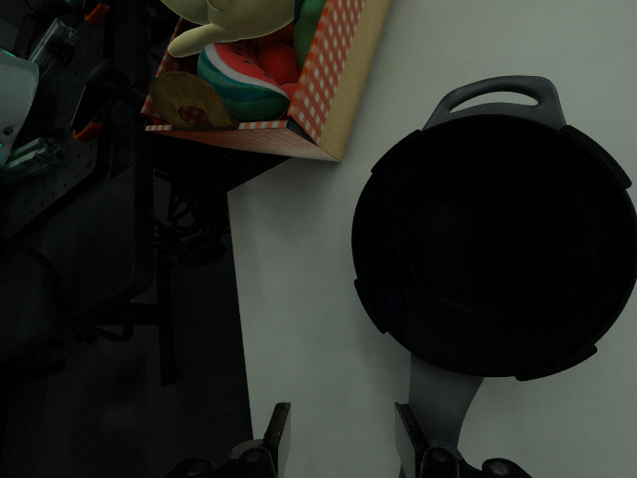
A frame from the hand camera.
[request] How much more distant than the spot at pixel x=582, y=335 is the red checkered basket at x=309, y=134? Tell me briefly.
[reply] 10.6 cm.
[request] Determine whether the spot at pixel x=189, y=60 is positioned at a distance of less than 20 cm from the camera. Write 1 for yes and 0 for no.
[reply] 0
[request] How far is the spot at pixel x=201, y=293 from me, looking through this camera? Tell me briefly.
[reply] Close to 146.4 cm.
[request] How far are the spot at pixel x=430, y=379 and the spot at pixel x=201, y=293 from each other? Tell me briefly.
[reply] About 145.9 cm apart.
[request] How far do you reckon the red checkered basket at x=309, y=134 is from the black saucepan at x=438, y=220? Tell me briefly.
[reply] Straight line: 10.9 cm.
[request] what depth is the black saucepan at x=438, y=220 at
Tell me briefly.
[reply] I'd say 21.3 cm.
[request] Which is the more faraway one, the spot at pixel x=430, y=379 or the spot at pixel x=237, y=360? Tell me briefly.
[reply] The farther one is the spot at pixel x=237, y=360.
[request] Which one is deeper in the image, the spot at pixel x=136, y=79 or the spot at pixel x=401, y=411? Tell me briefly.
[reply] That's the spot at pixel x=136, y=79.
